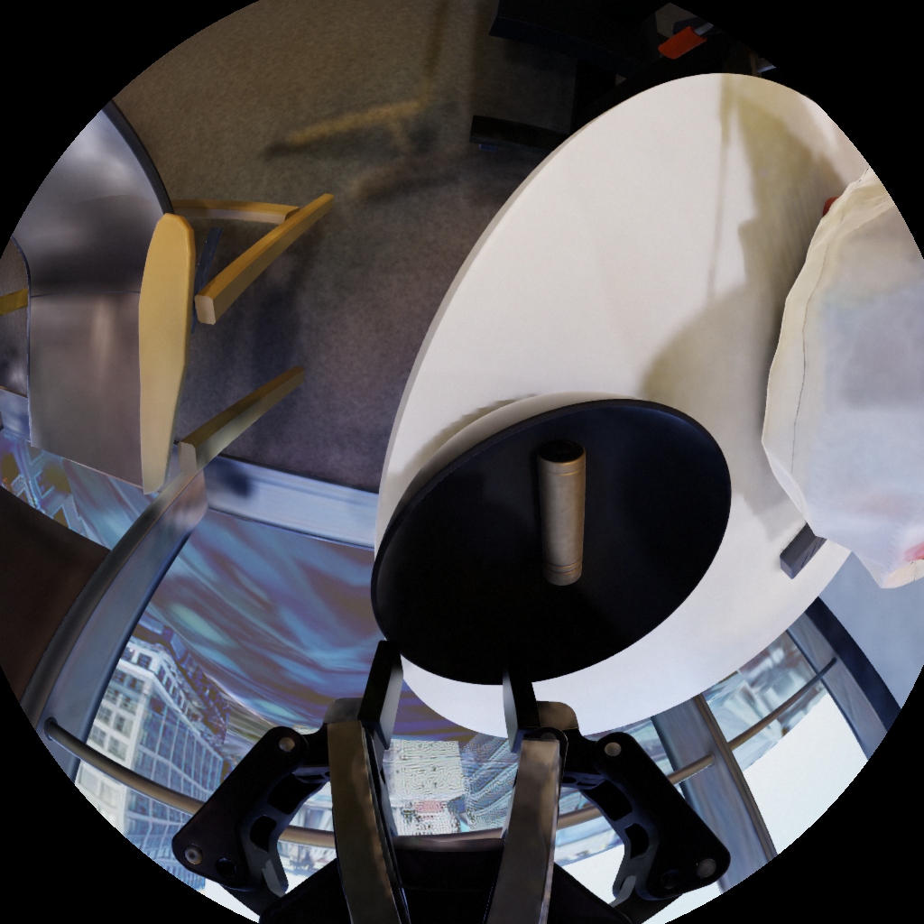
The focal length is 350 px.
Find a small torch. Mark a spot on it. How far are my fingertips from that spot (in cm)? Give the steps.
Where the fingertips would meet: pixel (451, 656), depth: about 11.9 cm
Small torch: pixel (567, 500), depth: about 16.1 cm
Ahead = object depth - fingertip depth = 16.1 - 11.9 = 4.2 cm
Right of the fingertips: about 5.4 cm
Down from the fingertips: about -5.6 cm
Distance = sqrt(ahead^2 + right^2 + down^2) = sqrt(4.2^2 + 5.4^2 + (-5.6)^2) = 8.8 cm
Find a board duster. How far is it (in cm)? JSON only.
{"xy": [806, 544], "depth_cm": 26.4}
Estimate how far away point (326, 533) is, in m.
1.074
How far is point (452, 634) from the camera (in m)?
0.181
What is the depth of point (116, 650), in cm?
42.6
